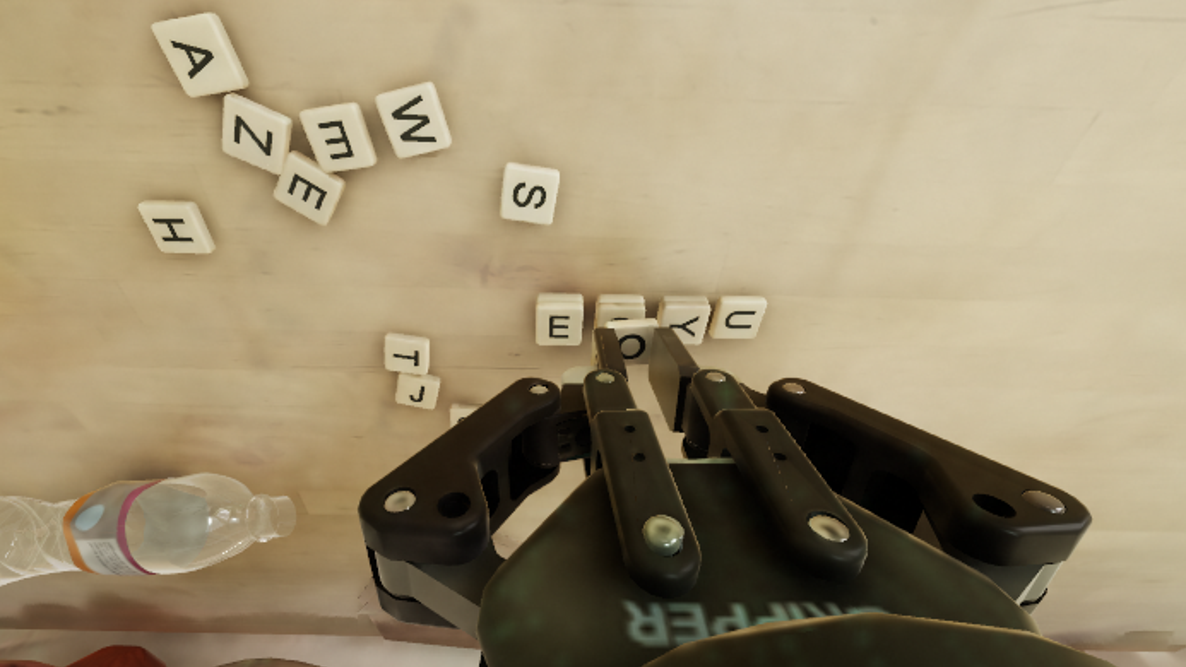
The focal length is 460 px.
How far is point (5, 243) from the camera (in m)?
0.179
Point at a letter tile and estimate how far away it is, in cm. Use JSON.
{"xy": [218, 60], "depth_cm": 13.6}
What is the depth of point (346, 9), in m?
0.133
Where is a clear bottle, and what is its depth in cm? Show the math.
Pixel: (4, 553)
Opposite edges: (97, 489), (106, 574)
Size in pixels = √((106 - 97)² + (574 - 489)²) = 85 px
True size ≈ 4.5 cm
Distance from the camera = focal length · true size / size in pixels = 460 · 4.5 / 85 = 24.4 cm
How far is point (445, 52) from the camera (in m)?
0.139
